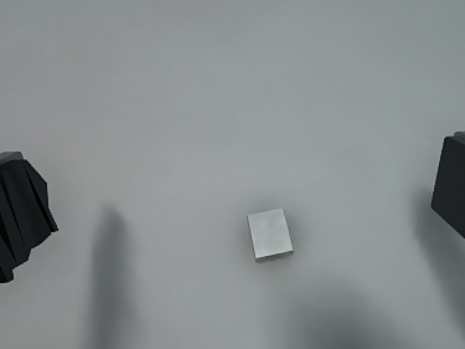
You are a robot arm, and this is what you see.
the point at (205, 104) left/right of gripper	Left
planar TCP move to the grey staple strip at (275, 240)	Right 9 millimetres and down 23 millimetres
approach-axis distance from the fingertips to the grey staple strip at (275, 240)	10 millimetres
